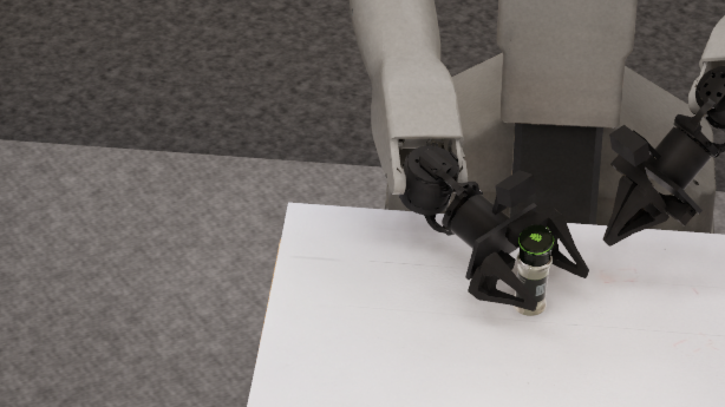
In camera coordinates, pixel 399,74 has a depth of 3.5m.
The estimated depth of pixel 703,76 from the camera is 3.4m.
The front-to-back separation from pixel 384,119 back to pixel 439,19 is 1.8m.
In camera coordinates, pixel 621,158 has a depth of 3.4m.
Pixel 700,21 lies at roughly 5.3m from the camera.
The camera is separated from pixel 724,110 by 3.3m.
